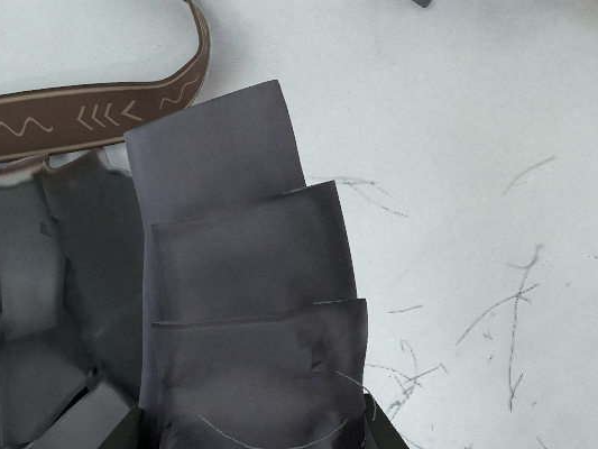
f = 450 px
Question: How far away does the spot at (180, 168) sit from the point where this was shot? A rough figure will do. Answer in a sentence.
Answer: Measured from the camera, the spot at (180, 168) is 11 centimetres away.

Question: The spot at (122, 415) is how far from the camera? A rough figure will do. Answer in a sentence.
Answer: From the lens, the spot at (122, 415) is about 23 centimetres away.

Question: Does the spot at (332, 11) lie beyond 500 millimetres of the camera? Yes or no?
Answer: no

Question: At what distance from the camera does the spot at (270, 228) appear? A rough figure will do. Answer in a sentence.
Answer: Measured from the camera, the spot at (270, 228) is 10 centimetres away.

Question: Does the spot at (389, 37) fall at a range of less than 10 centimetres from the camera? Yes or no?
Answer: no

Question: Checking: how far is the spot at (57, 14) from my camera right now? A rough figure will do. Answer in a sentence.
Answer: In this image, the depth of the spot at (57, 14) is roughly 27 centimetres.

